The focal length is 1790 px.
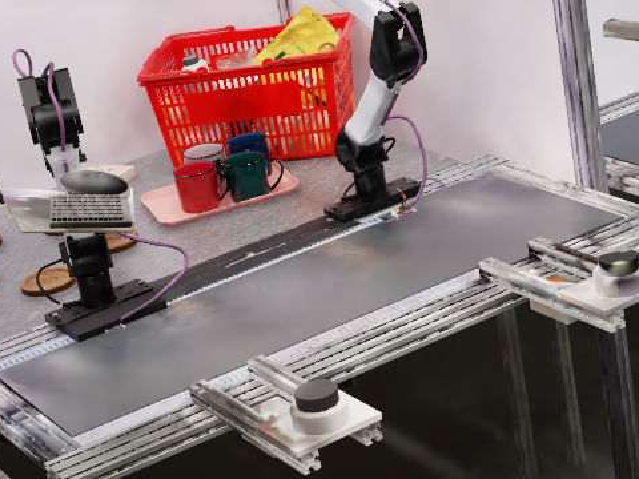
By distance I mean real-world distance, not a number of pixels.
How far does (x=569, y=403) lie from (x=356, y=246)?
82.3 centimetres

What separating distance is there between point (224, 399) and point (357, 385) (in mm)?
1761

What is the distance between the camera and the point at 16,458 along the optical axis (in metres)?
4.511

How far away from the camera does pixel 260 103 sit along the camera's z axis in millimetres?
3837

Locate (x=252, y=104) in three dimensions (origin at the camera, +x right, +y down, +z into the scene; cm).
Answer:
(-14.4, -29.0, 384.1)

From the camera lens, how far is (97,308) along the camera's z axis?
325.3cm

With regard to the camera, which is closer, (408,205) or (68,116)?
(68,116)

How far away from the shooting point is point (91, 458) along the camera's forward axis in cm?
276.8

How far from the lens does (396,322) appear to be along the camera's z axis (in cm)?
302.6

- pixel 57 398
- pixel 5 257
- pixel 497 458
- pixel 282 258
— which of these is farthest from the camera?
pixel 497 458

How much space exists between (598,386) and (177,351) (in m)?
1.570

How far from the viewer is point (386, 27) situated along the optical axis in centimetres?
325.5

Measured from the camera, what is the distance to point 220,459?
4317mm

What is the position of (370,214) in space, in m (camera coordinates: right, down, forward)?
(0.101, -0.048, 3.516)

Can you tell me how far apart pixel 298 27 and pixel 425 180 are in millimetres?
705

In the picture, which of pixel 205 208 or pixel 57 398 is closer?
pixel 57 398

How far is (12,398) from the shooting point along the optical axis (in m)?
3.011
